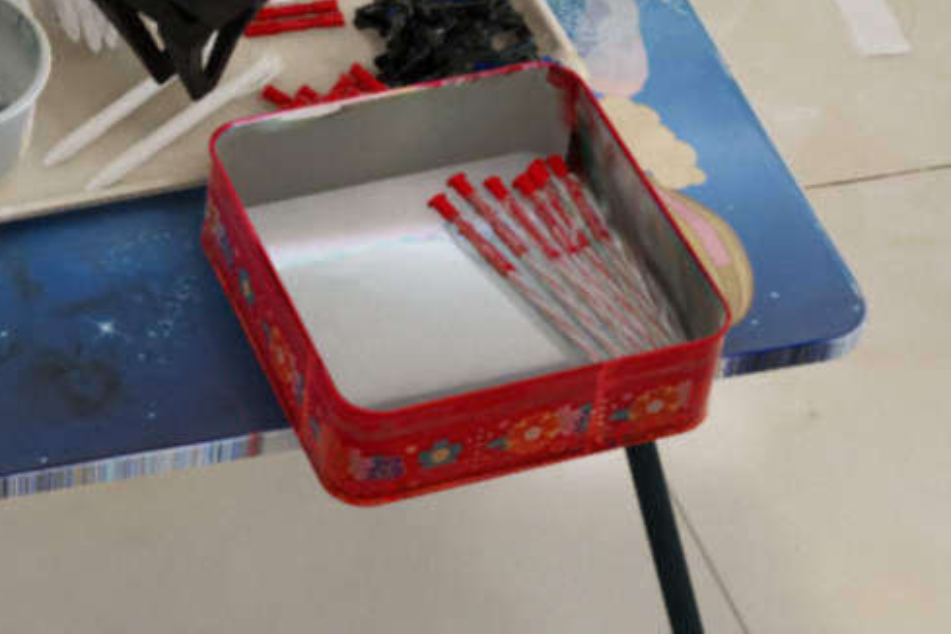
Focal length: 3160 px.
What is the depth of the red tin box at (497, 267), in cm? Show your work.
Physical size ≈ 20.3 cm
Opposite edges: (243, 328), (676, 225)
Size in pixels = √((676 - 243)² + (328 - 225)²) = 445 px
Depth = focal length × physical size / size in pixels = 3160 × 20.3 / 445 = 144.2 cm
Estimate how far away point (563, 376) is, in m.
1.353
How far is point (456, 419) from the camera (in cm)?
134.8
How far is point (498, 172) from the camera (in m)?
1.530
